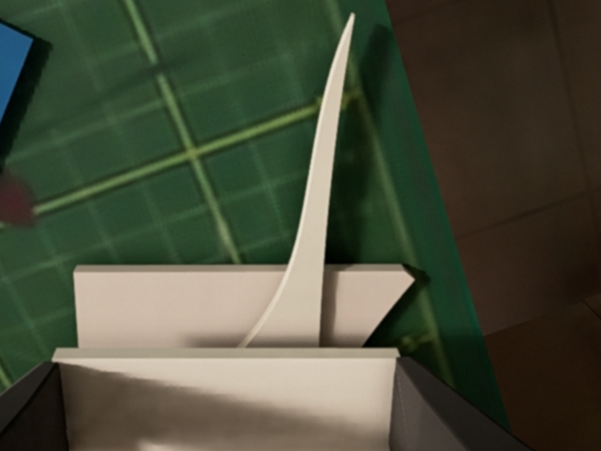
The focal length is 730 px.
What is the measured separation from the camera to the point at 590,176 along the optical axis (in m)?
0.94

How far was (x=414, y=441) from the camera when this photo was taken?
0.10 meters

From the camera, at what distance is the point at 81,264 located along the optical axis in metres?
0.13

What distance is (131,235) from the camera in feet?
0.42

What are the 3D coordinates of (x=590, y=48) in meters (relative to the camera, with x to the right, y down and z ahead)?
(0.338, -0.207, 0.883)

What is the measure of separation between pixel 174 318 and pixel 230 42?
0.160 ft

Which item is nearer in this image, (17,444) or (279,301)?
(17,444)

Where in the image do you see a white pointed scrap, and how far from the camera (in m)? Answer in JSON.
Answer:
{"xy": [274, 328], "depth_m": 0.129}

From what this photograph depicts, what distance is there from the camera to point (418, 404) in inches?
3.85

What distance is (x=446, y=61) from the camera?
0.87 m

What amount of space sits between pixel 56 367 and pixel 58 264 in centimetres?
2.8

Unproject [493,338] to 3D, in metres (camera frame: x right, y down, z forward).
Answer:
(0.258, 0.152, 1.003)

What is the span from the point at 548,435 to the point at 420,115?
38.9 cm

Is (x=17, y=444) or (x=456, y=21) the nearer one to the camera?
(x=17, y=444)

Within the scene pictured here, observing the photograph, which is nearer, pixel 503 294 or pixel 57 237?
pixel 57 237

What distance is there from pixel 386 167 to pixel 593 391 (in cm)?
82.0

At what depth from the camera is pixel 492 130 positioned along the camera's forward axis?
35.73 inches

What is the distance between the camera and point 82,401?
0.359 ft
